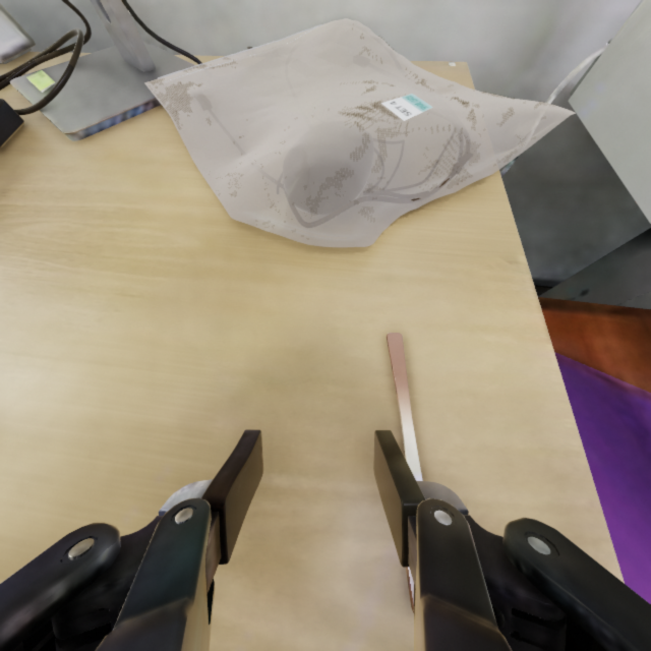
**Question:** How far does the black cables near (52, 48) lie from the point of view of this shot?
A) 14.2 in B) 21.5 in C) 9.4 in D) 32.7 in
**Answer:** A

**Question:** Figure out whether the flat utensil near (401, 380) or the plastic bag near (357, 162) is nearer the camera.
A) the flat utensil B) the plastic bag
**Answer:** A

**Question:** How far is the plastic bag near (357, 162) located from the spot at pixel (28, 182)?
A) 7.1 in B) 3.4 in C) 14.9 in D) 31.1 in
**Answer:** C

